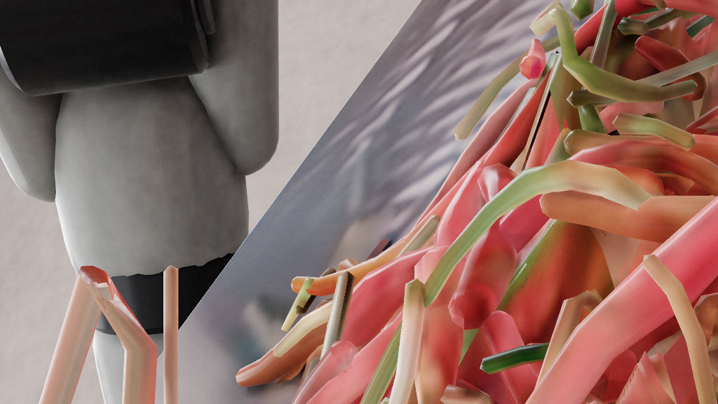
Q1. I want to know how far pixel column 600, row 200 is from pixel column 517, row 170. Give it in centimetres. Just the number.
A1. 4.7

Q2. Is it more than 10 centimeters from the camera to pixel column 90, row 304?
A2. Yes

Q3. distance from camera to pixel column 512, row 341 in centimetres? Just the number.
A3. 21.2

Q4. How far from the camera would you say pixel column 33, row 135 is in centimetres? Just the number.
A4. 44.7

Q5. Which object lies further away from the lens, pixel column 152, row 111 or pixel column 517, row 170?
A5. pixel column 152, row 111

